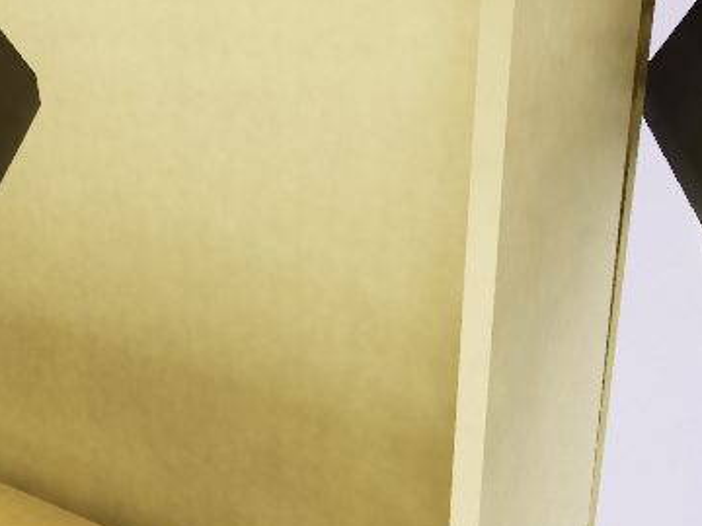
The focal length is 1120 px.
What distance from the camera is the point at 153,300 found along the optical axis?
0.13 m

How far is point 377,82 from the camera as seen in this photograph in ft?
0.36

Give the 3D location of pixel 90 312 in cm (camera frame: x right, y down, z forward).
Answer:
(-3.3, 0.6, 14.1)

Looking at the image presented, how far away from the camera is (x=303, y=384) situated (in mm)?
122

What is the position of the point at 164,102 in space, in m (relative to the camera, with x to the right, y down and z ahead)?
(-0.021, -0.018, 0.126)

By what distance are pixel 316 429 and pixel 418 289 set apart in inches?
0.87

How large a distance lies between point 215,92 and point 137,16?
0.54 inches

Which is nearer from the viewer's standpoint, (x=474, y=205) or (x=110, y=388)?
(x=474, y=205)

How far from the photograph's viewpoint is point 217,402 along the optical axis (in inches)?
5.15

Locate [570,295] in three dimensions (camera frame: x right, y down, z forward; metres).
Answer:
(0.016, 0.002, 0.081)

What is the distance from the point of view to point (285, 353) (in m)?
0.12

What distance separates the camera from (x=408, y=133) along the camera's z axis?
108 millimetres

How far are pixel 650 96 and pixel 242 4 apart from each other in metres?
0.04

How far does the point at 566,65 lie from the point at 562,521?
0.130 ft

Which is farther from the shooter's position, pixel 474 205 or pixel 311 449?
pixel 311 449

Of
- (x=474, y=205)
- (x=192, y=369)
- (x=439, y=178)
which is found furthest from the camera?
(x=192, y=369)

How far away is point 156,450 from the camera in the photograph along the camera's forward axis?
139mm

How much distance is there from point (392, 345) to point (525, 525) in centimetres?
3.9

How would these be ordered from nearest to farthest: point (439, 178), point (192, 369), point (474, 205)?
point (474, 205) < point (439, 178) < point (192, 369)

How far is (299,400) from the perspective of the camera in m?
0.12

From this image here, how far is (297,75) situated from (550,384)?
0.05 meters

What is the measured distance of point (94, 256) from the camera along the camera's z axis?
0.14 meters

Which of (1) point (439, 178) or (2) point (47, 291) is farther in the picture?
(2) point (47, 291)
